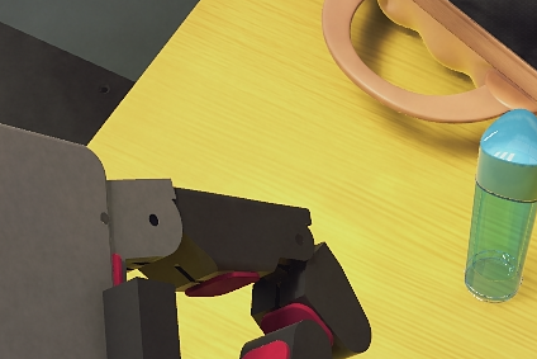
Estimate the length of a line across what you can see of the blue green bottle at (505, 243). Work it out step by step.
Real size: about 3.5 cm
Edges: (468, 235), (527, 248)
Size in pixels = sqrt((527 - 468)^2 + (248 - 235)^2) = 60 px
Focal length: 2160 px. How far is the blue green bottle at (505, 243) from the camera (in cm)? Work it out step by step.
Depth = focal length * real size / size in pixels = 2160 * 3.5 / 60 = 126.0 cm
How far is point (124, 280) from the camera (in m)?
0.956
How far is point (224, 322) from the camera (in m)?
1.290
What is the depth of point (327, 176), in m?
1.355
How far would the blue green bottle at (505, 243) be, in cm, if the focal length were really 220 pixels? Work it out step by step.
Depth = focal length * real size / size in pixels = 220 * 3.5 / 60 = 12.8 cm
